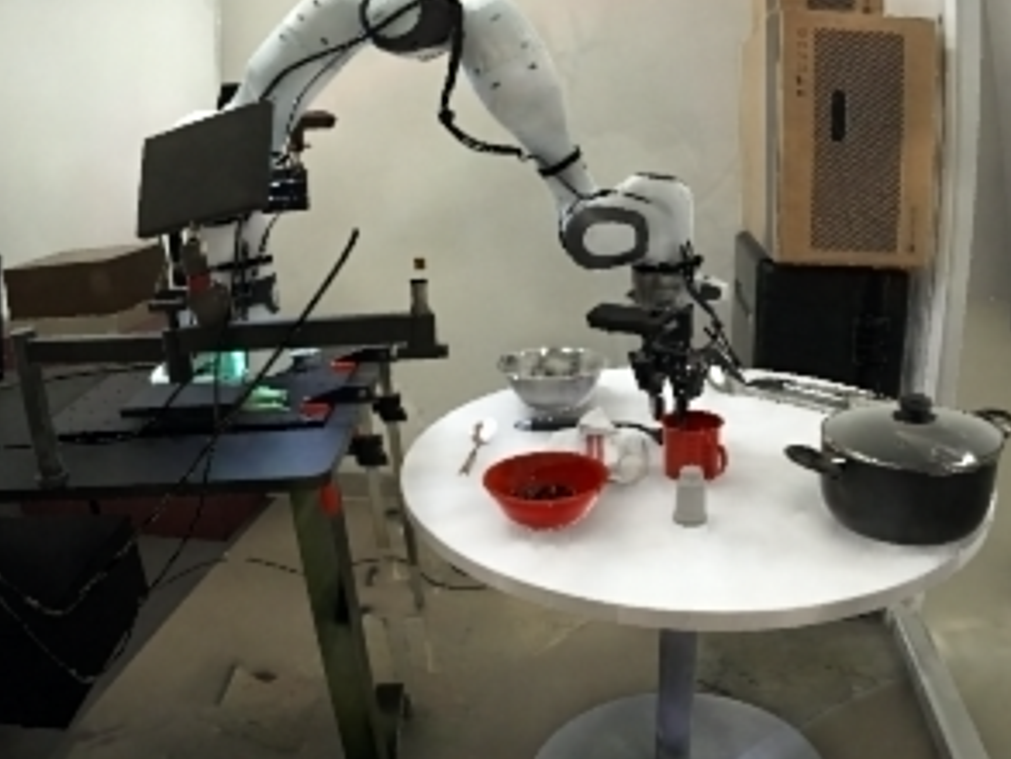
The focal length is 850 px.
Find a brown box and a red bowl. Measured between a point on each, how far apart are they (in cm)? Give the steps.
Brown box: at (125, 288), depth ≈ 232.2 cm
Red bowl: at (567, 464), depth ≈ 114.5 cm
Gap across the image ≈ 146.7 cm
Depth gap = 232.2 - 114.5 = 117.7 cm
Distance = √(gap across the image² + depth gap²) = √(146.7² + 117.7²) = 188.1 cm
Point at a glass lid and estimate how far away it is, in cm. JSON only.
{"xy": [943, 432], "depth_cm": 98.3}
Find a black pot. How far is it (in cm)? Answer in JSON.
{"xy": [905, 522], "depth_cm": 96.0}
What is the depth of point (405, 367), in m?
2.66
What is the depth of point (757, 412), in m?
1.45
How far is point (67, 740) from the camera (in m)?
1.58
